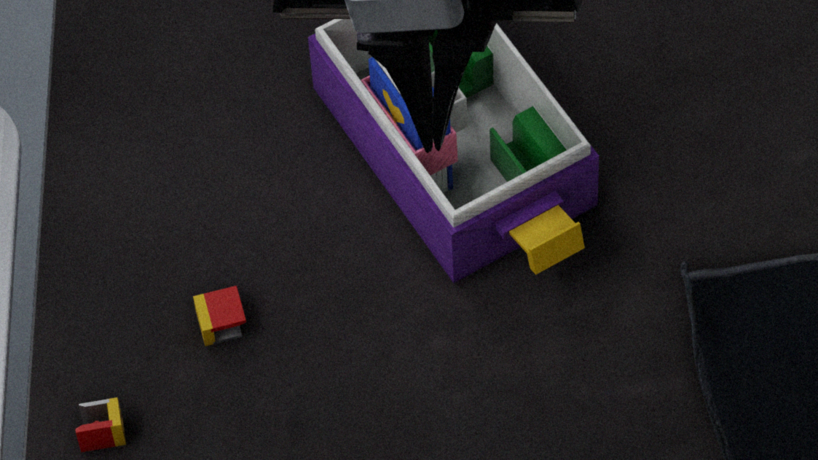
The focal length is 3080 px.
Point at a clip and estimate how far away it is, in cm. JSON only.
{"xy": [97, 415], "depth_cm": 188.4}
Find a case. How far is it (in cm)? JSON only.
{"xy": [530, 143], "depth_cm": 194.6}
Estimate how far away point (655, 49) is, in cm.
202.2
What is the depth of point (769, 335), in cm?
189.8
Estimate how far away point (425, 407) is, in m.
1.890
